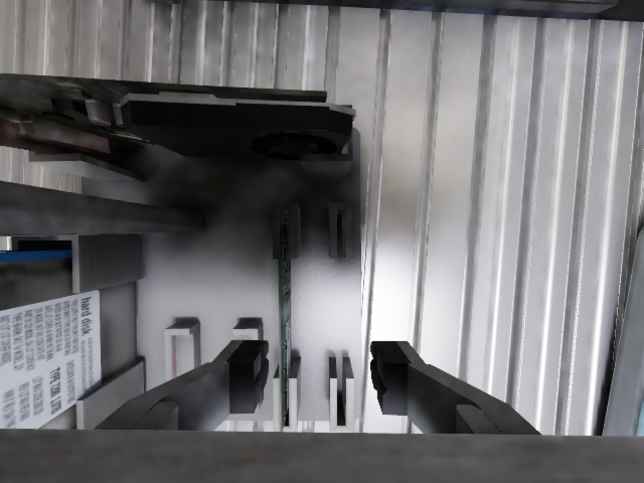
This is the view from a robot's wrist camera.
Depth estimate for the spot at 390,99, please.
Approx. 14.7 centimeters.
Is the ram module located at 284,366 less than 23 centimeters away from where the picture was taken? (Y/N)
Y.
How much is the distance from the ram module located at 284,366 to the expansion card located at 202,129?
Approx. 13.2 centimeters.
